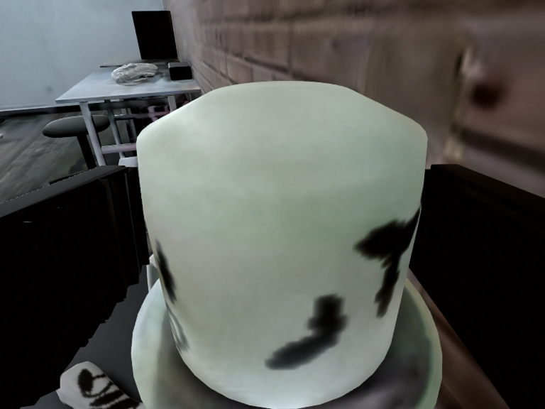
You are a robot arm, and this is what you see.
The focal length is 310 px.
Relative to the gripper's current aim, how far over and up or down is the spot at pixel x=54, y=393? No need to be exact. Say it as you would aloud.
Left by seventeen centimetres / down by eighteen centimetres
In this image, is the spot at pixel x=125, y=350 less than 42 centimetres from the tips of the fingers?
Yes
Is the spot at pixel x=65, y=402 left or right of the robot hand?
Left
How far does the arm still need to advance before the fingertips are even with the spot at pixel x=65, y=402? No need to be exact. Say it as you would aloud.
Eight centimetres
